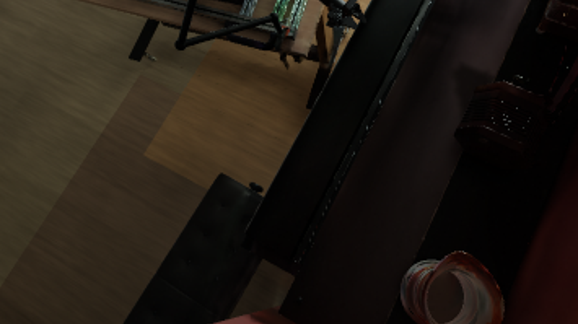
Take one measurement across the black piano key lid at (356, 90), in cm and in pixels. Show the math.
Real size: about 17.9 cm
Opposite edges: (330, 76), (374, 99)
Apparent size = sqrt((374 - 330)^2 + (99 - 76)^2) = 50 px
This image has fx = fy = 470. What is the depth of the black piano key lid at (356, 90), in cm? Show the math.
Depth = focal length * real size / apparent size = 470 * 17.9 / 50 = 168.3 cm
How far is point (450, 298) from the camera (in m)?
1.003
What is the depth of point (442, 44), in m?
1.196
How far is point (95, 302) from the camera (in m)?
2.385
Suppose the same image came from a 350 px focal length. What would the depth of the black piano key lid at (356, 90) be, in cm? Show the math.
Depth = focal length * real size / apparent size = 350 * 17.9 / 50 = 125.3 cm
